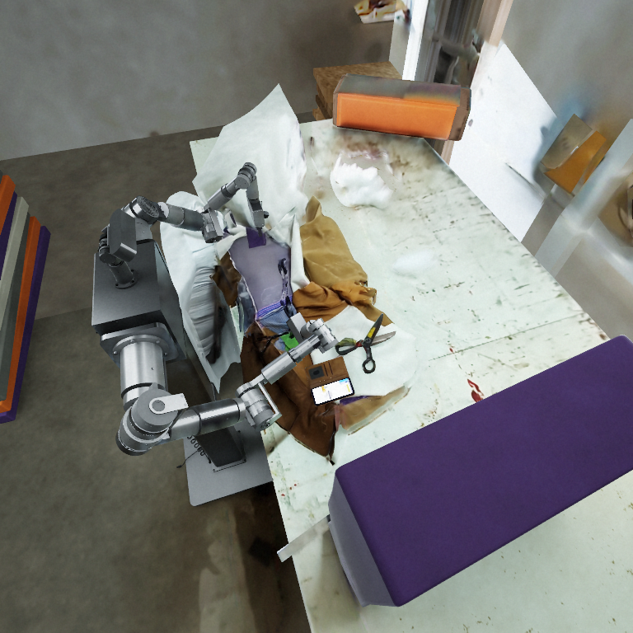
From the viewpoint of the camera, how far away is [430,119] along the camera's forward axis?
2.590m

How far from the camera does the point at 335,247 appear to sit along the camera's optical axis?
5.874 ft

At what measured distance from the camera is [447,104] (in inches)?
98.77

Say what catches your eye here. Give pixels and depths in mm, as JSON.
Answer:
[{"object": "smartphone", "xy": [328, 387], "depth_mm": 1537}, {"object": "black scissors", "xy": [375, 329], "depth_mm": 1622}, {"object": "lavender cloth", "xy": [262, 293], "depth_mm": 1672}, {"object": "purple block", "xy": [424, 538], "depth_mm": 683}, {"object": "orange block", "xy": [435, 111], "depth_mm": 2546}, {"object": "white stuffing wad", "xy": [414, 263], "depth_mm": 1948}]

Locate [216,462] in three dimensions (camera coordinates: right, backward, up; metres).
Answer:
(-0.557, -2.151, -0.814)

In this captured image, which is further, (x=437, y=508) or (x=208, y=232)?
(x=208, y=232)

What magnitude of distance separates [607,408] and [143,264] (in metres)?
1.201

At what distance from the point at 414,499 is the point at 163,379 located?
663mm

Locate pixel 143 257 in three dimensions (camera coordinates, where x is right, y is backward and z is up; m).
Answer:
(-0.499, -1.118, 0.170)

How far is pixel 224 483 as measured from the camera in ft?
7.135

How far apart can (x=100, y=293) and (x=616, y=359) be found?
1.293 m

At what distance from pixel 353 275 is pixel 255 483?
1304 millimetres

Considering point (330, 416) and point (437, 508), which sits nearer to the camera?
point (437, 508)

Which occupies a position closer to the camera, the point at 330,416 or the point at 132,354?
the point at 132,354

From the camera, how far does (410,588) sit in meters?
0.640

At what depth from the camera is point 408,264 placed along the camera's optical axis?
6.360 ft

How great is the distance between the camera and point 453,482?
738mm

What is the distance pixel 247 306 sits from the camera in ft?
5.534
